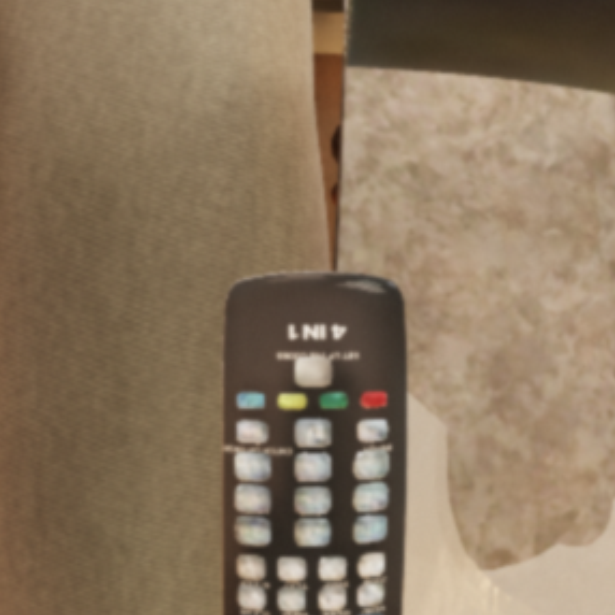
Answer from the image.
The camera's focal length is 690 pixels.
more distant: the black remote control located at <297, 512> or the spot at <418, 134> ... The spot at <418, 134>.
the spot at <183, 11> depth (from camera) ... 31.3 cm.
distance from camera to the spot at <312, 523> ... 15.7 cm.
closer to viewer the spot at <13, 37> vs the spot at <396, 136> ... The spot at <13, 37>.
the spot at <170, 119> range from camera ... 30.7 cm.
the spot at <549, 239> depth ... 44.0 cm.
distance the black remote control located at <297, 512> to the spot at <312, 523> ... 0.4 cm.
